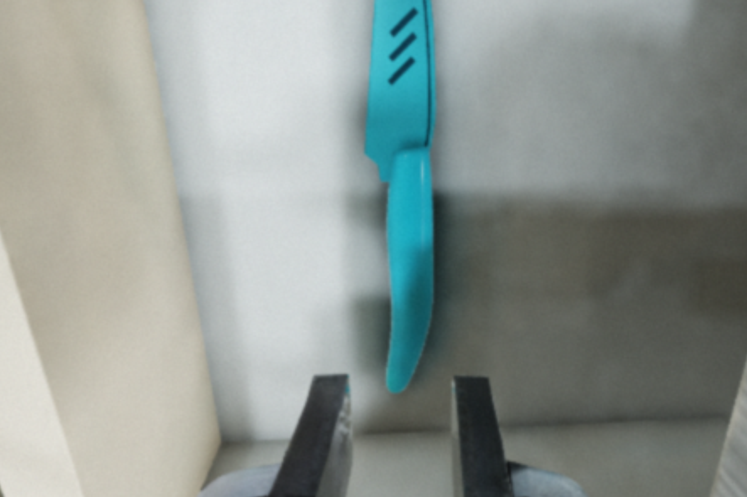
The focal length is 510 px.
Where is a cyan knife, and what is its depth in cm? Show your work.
Pixel: (405, 292)
Edges: (409, 148), (409, 382)
Span in the image = 382 − 148 = 234 px
Physical span ≈ 9.8 cm
Distance from the camera = focal length × physical span / span in the image = 510 × 9.8 / 234 = 21.4 cm
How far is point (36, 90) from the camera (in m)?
0.118
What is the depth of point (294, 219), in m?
0.207
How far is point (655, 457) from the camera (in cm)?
23.4
